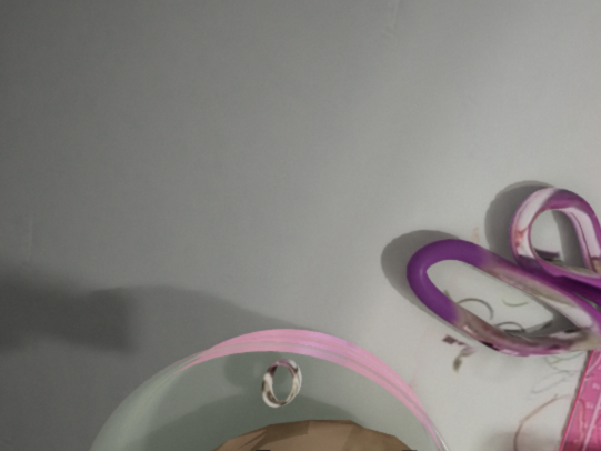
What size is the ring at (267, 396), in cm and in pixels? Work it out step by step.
True span: about 2.2 cm
Opposite edges: (281, 359), (281, 406)
Span in pixels = 406 - 359 = 47 px
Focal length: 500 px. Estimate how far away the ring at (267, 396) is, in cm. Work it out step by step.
Distance from the camera = focal length * true span / span in pixels = 500 * 2.2 / 47 = 23.4 cm
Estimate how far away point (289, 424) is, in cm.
23.2
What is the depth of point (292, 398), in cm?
23.5
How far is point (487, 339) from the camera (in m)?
0.231
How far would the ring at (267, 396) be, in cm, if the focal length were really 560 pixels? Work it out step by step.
Distance from the camera = focal length * true span / span in pixels = 560 * 2.2 / 47 = 26.2 cm
